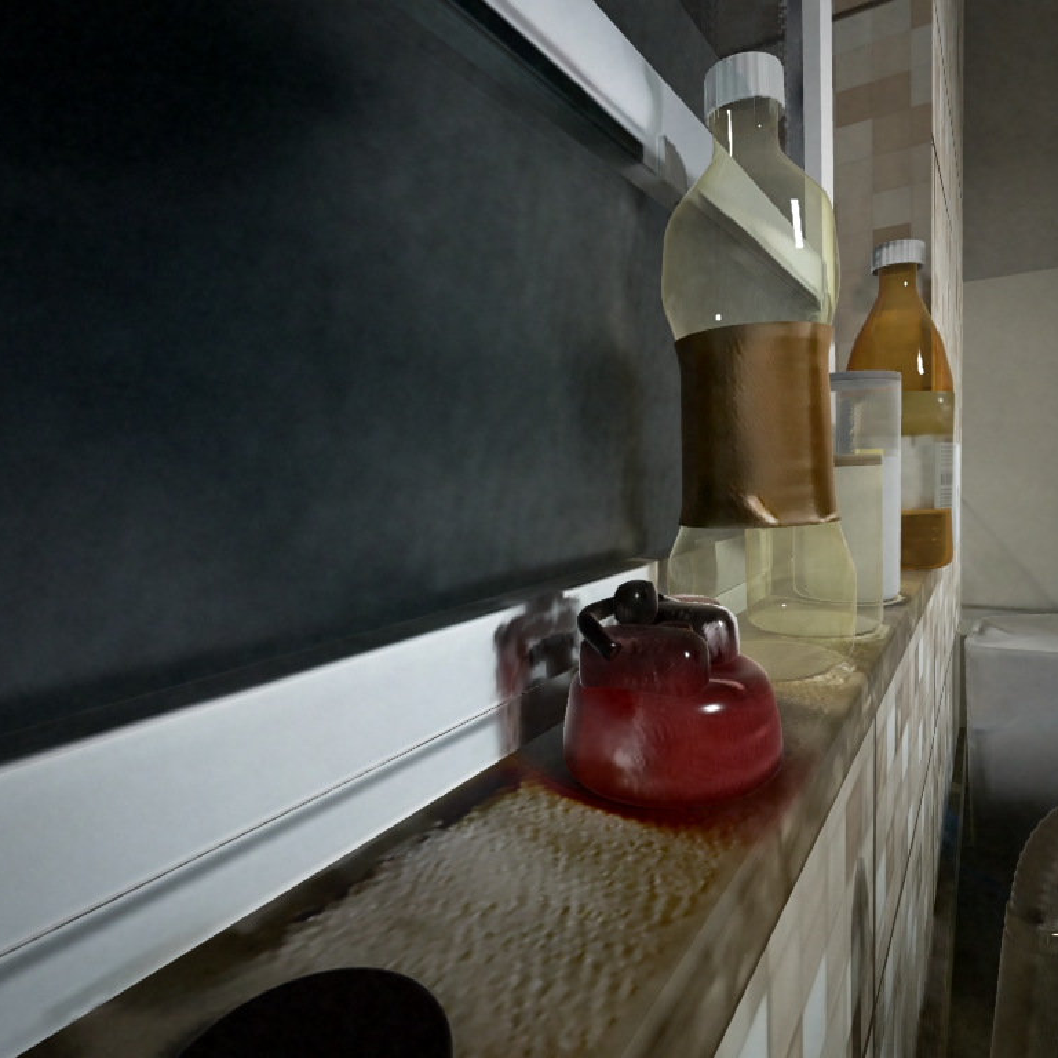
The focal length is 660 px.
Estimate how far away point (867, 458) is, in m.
0.279
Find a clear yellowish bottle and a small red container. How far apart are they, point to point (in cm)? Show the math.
Clear yellowish bottle: pixel (761, 316), depth ≈ 22.1 cm
Small red container: pixel (664, 695), depth ≈ 14.9 cm
Gap in the image plane ≈ 11.4 cm
Depth gap = 22.1 - 14.9 = 7.2 cm
Straight-line distance = sqrt(gap in the image plane^2 + depth gap^2) = sqrt(11.4^2 + 7.2^2) = 13.5 cm
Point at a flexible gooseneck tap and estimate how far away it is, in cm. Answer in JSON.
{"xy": [1043, 904], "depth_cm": 18.8}
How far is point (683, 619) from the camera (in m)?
0.174
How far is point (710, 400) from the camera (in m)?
0.232
